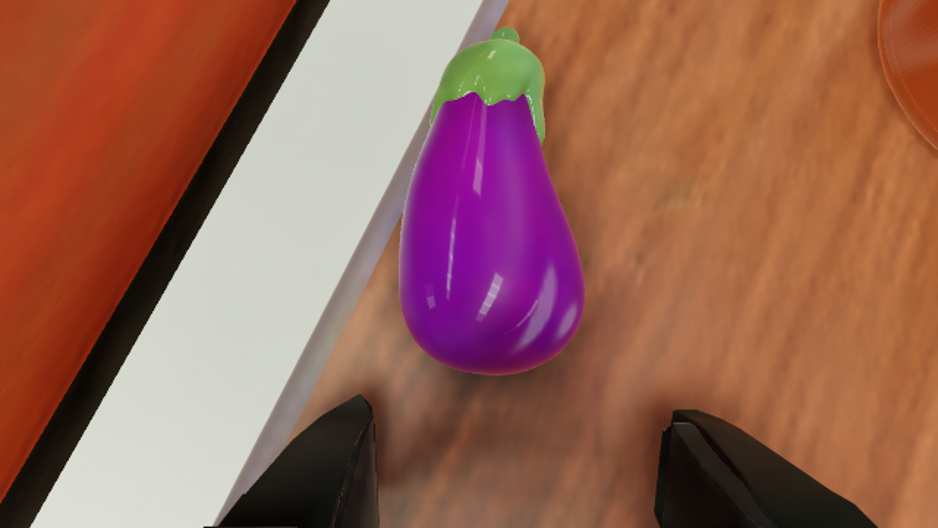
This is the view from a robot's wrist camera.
gripper to the spot at pixel (x=905, y=489): go left or go right?
right
gripper to the spot at pixel (x=562, y=371): go left or go right?
right
Quick one: in the hand's frame, is the purple eggplant up or down from the tool line, and how far? Measure in m. Number only. Count up as positive.
0.048
How much further along its pointing direction must the tool tip go to reach the level of the purple eggplant? Measure in m. Number only.
0.007
Report the distance the spot at pixel (x=562, y=371) lies ahead of the fingertips along the gripper's heading. Measure in m. Number only.
0.015
Report the horizontal and vertical correction that brings the gripper in line with the spot at pixel (x=557, y=267). Measure in m. Number only. Use signs: + is right and up.
0.008, 0.037
How much lateral travel brings the tool tip in line with the purple eggplant? Measure in m. Number only. Use signs: + is right.
-0.002
how far do the fingers have to go forward to get to the spot at pixel (x=905, y=489)
Measure in m. Number only.
0.007
